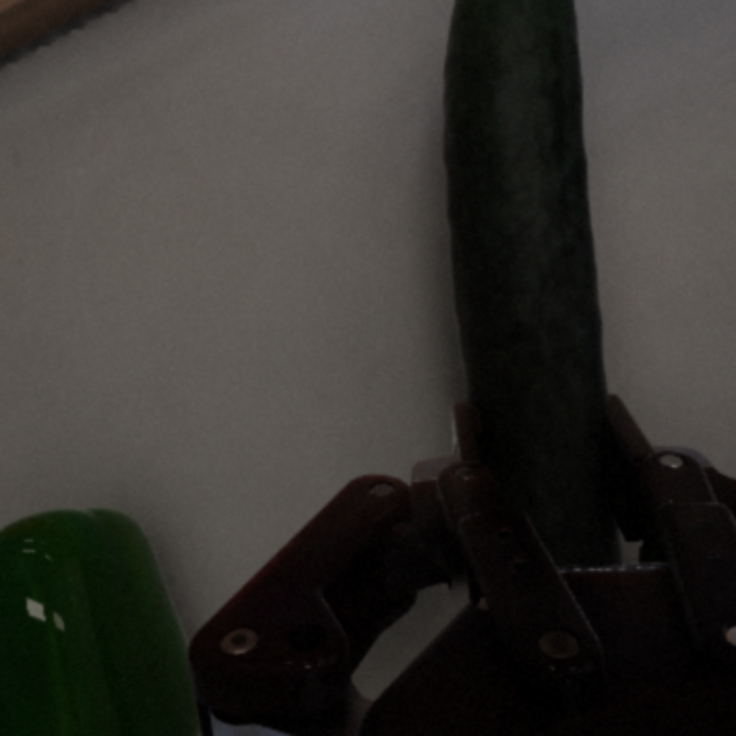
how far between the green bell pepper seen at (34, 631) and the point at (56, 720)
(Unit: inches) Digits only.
0.9
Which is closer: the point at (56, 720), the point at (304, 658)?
point at (304, 658)
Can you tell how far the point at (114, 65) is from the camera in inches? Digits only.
11.7
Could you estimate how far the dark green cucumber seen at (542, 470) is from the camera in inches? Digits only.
7.3
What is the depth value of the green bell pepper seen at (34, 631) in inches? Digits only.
8.1
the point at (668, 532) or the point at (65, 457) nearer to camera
point at (668, 532)
